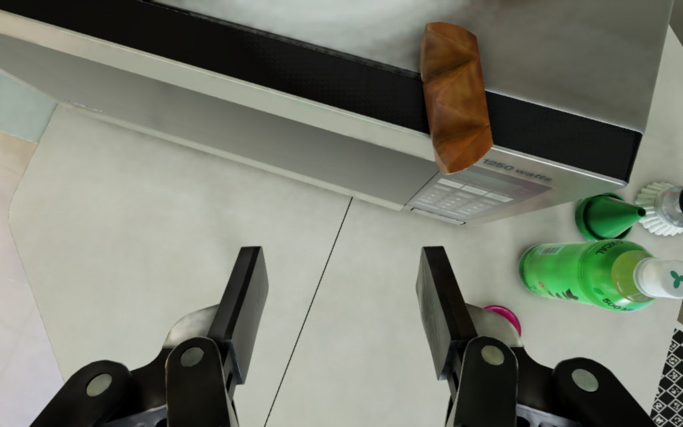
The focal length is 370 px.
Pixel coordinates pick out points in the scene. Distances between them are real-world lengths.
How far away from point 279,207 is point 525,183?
0.335 m

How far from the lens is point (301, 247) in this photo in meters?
0.497

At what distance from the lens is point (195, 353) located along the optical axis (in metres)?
0.086

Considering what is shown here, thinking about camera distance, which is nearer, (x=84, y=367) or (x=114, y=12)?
(x=84, y=367)

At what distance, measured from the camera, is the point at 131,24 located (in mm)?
212

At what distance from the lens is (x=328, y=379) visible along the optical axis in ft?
1.559

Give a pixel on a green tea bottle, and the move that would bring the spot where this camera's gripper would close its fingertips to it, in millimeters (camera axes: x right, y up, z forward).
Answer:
(570, 271), offset (226, -41, 230)

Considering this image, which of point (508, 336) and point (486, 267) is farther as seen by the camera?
point (486, 267)

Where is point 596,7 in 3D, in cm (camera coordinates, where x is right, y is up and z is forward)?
(14.2, 11.4, 20.4)

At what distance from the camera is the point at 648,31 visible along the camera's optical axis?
0.661 feet

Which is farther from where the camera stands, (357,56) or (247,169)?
(247,169)

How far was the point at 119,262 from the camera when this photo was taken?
501mm

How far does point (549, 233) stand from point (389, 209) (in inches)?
8.46

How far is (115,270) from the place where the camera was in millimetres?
500

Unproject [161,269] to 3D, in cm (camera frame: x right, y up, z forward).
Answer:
(-24.4, -7.6, 49.8)

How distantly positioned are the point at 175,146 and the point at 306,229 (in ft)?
0.726

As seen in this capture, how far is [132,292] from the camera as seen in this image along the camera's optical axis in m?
0.495

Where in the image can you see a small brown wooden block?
(445, 47)

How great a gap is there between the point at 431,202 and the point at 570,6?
21.0cm
